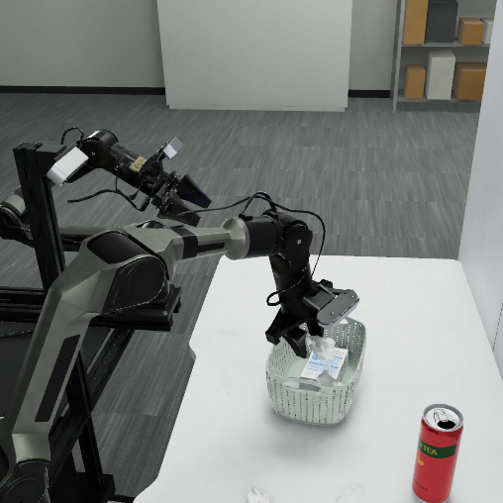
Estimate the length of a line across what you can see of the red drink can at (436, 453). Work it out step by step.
Actual span ~ 5.5 cm
Edges: (416, 450), (457, 457)
Apparent span = sqrt((457 - 416)**2 + (457 - 450)**2) = 42 px
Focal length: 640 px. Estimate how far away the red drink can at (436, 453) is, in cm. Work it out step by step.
Distance from the camera = focal length * actual span / apparent span = 640 * 5.5 / 42 = 83.8 cm
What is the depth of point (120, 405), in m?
2.260
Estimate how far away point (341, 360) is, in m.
1.162
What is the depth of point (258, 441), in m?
1.047
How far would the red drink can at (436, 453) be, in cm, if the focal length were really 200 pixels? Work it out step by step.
Distance from the camera = focal length * actual span / apparent span = 200 * 5.5 / 42 = 26.2 cm
